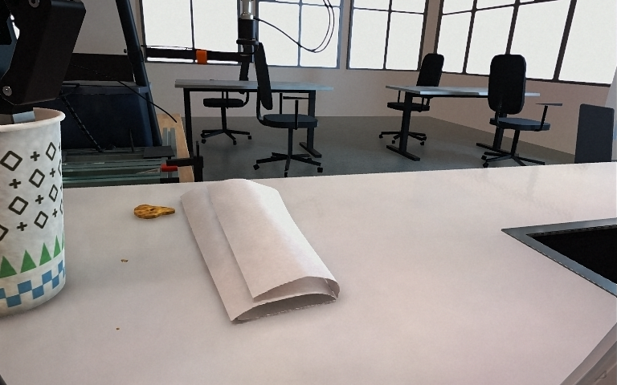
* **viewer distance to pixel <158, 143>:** 103.8cm
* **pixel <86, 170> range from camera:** 79.8cm
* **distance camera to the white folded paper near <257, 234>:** 31.2cm
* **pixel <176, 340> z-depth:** 22.4cm
